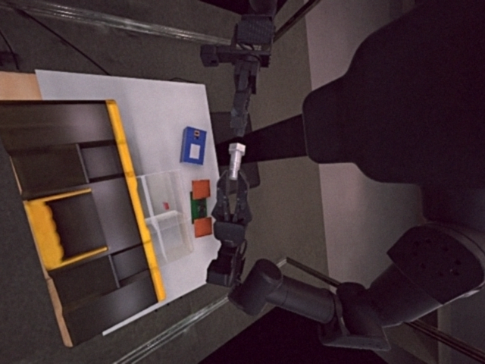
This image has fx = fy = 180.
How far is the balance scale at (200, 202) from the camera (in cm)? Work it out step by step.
True size ~ 22.0 cm
Opposite edges: (199, 179), (202, 236)
Size in pixels = sqrt((202 - 199)**2 + (236 - 179)**2) = 57 px
Distance = focal length * true size / size in pixels = 180 * 22.0 / 57 = 69.5 cm
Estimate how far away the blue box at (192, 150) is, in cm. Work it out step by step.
True size ~ 13.5 cm
Opposite edges: (191, 164), (195, 128)
Size in pixels = sqrt((195 - 191)**2 + (164 - 128)**2) = 36 px
Distance = focal length * true size / size in pixels = 180 * 13.5 / 36 = 67.5 cm
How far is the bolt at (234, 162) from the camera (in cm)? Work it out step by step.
True size ~ 6.5 cm
Opposite edges: (232, 179), (237, 151)
Size in pixels = sqrt((237 - 232)**2 + (179 - 151)**2) = 28 px
Distance = focal length * true size / size in pixels = 180 * 6.5 / 28 = 41.8 cm
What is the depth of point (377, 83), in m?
0.280
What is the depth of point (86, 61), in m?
1.017
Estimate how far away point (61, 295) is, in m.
0.284
